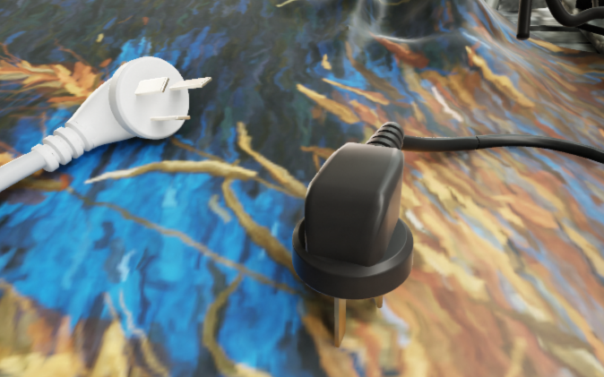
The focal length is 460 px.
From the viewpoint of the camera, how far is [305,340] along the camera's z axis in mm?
129

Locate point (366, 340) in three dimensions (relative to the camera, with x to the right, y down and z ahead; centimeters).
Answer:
(1.8, 4.3, 12.9)

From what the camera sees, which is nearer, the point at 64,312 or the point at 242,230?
the point at 64,312

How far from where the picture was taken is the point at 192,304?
136 millimetres

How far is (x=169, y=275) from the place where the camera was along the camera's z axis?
14.4cm

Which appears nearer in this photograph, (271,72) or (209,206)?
(209,206)

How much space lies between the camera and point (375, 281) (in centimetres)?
11.0

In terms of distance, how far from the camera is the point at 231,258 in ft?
0.489

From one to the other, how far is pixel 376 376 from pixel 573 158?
13.1 cm

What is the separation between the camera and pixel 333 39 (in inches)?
10.01

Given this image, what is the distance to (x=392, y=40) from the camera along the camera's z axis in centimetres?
25.6

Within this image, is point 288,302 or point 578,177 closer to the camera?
point 288,302

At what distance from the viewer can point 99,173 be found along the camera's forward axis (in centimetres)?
17.7

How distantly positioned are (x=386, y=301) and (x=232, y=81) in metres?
0.140

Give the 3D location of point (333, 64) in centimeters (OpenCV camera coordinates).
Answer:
(1.7, -6.6, 24.3)

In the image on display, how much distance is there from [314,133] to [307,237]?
0.306 ft

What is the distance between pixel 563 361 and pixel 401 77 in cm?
15.2
